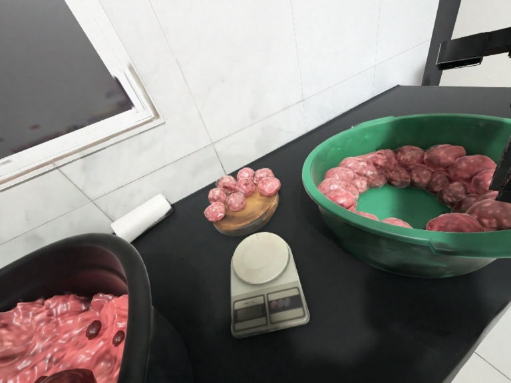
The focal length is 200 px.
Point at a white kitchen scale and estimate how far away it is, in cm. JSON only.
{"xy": [273, 305], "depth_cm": 39.3}
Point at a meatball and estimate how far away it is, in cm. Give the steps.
Position in the image: (215, 212)
Endpoints: (206, 218), (224, 205)
Size in the image = sqrt((224 - 206)^2 + (218 - 205)^2) = 22 px
Real size ≈ 6.4 cm
Distance from the camera = focal length * real size / size in the image = 200 * 6.4 / 22 = 58.2 cm
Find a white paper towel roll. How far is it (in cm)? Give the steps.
Position in the image: (138, 216)
Endpoints: (135, 208), (149, 228)
Size in the image = sqrt((149 - 135)^2 + (228 - 208)^2) = 24 px
Real size ≈ 8.6 cm
Distance from the camera = focal length * real size / size in the image = 200 * 8.6 / 24 = 71.7 cm
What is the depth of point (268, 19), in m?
0.690
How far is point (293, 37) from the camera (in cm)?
75.8
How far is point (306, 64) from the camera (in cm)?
83.0
